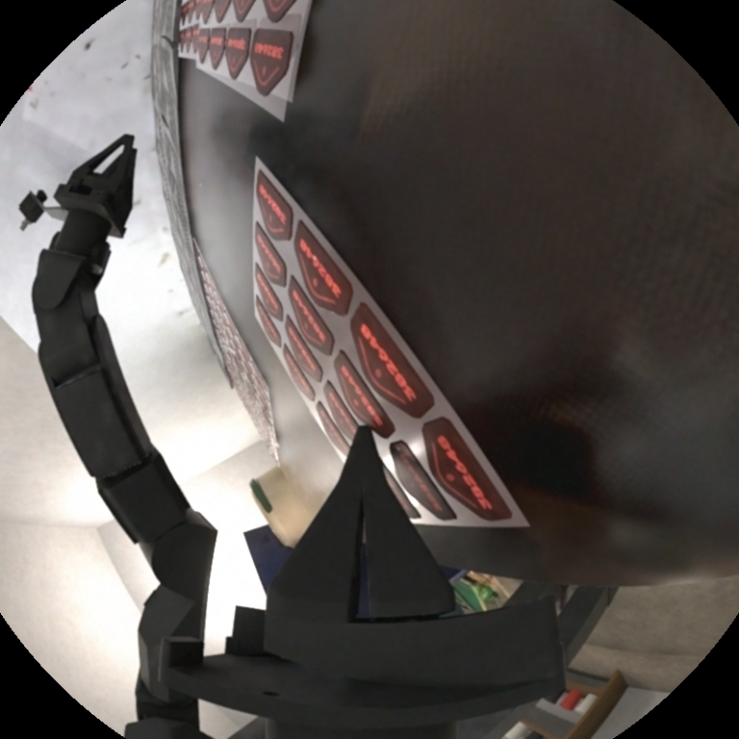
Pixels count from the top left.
<question>Find the depth of the spot at pixel (389,200).
(a) 0.062 metres
(b) 0.023 metres
(c) 0.014 metres
(d) 0.038 metres</question>
<answer>(a)</answer>
<question>Find the depth of the red sticker sheet at (306,292).
(a) 0.115 metres
(b) 0.064 metres
(c) 0.209 metres
(d) 0.378 metres</question>
<answer>(a)</answer>
<question>Find the depth of the spot at pixel (636,566).
(a) 0.041 metres
(b) 0.058 metres</question>
<answer>(a)</answer>
